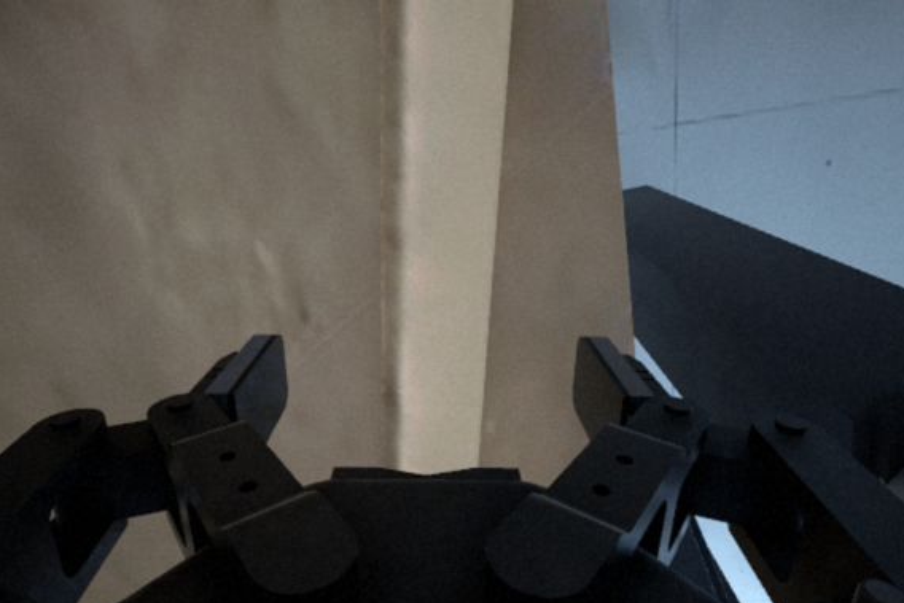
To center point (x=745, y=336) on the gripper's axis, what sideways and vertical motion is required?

right 24.3 centimetres, then down 9.3 centimetres

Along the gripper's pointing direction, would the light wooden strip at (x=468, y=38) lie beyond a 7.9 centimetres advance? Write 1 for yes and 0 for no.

1

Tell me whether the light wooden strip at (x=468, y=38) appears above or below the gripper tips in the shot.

above

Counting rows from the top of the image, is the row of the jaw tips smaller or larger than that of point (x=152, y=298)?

larger

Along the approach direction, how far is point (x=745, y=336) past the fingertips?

25.2 centimetres

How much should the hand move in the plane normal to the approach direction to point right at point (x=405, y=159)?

left 1.3 centimetres, then up 4.8 centimetres

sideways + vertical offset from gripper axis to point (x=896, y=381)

right 28.4 centimetres, then down 8.5 centimetres

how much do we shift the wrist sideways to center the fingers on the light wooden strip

right 1.5 centimetres

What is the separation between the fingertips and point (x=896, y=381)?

33.6 centimetres

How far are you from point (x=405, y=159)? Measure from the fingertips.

13.0 centimetres

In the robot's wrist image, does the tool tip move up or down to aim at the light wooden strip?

up

